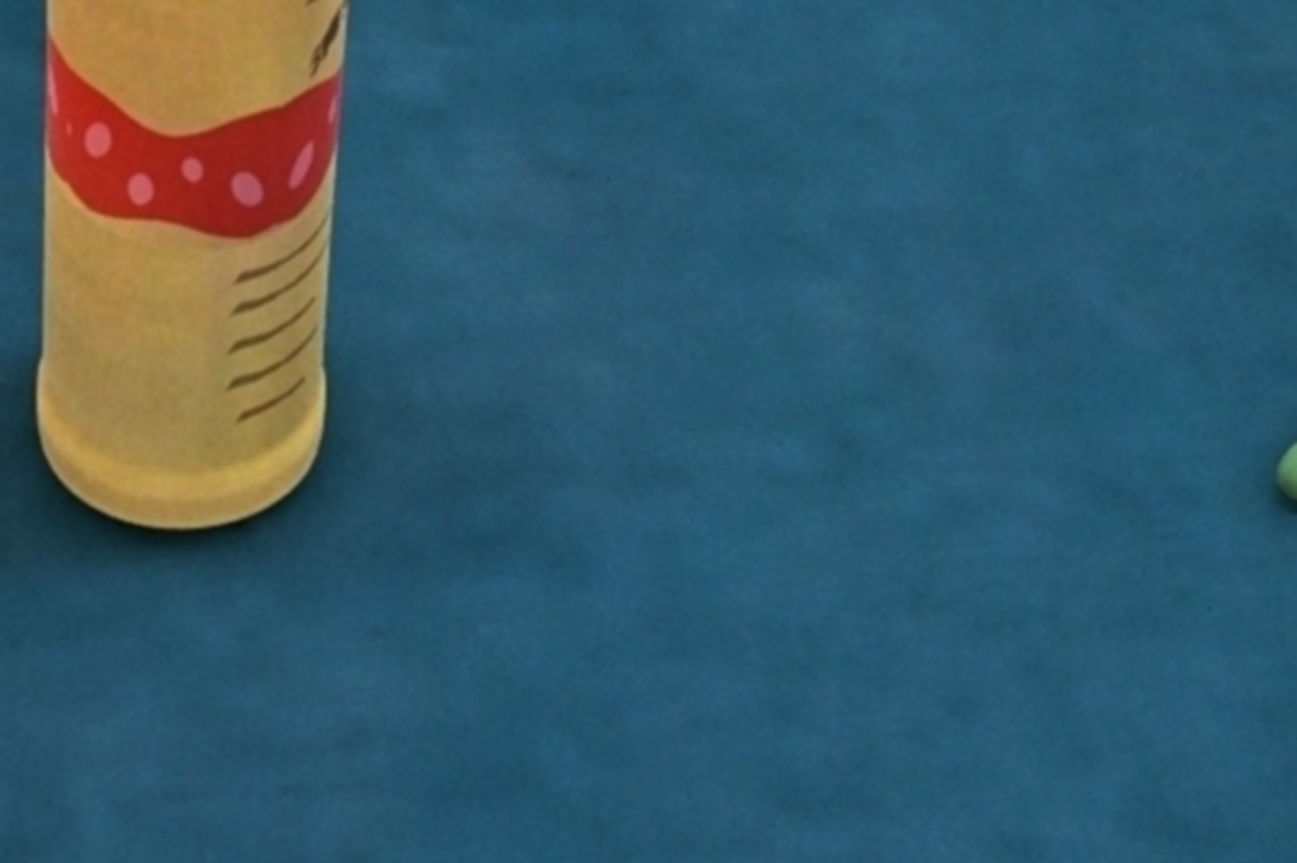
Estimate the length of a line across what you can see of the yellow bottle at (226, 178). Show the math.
True size ≈ 6.0 cm
Endpoints: (45, 175), (333, 180)
Apparent size = √((333 - 45)² + (180 - 175)²) = 288 px
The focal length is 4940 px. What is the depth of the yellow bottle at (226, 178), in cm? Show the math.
Distance = focal length · true size / apparent size = 4940 · 6.0 / 288 = 102.9 cm
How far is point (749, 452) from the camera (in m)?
1.12
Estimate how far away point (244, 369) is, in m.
1.05
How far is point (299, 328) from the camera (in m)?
1.05
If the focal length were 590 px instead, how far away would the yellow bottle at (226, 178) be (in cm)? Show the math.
Distance = focal length · true size / apparent size = 590 · 6.0 / 288 = 12.3 cm
